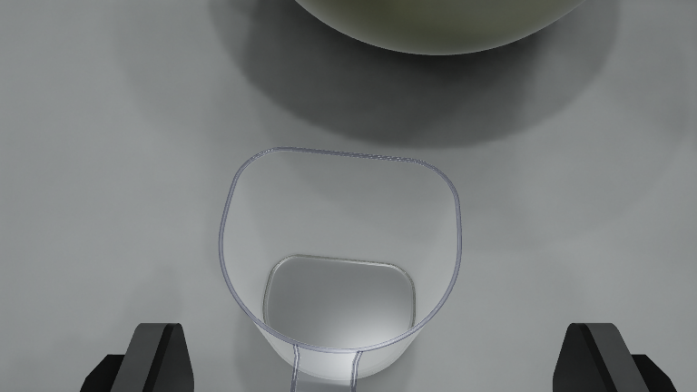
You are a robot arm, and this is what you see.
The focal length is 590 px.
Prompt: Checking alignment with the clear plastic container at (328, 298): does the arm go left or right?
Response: From what I can see, left.

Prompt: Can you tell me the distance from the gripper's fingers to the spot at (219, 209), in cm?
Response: I'd put it at 16.0cm.

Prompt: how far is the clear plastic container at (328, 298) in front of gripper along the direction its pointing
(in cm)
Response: That'd be 9.7cm.

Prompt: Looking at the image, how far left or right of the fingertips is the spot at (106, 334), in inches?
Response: 4.0in to the left.

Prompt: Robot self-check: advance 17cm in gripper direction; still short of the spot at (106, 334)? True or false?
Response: False

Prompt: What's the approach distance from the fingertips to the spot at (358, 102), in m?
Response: 0.185m.

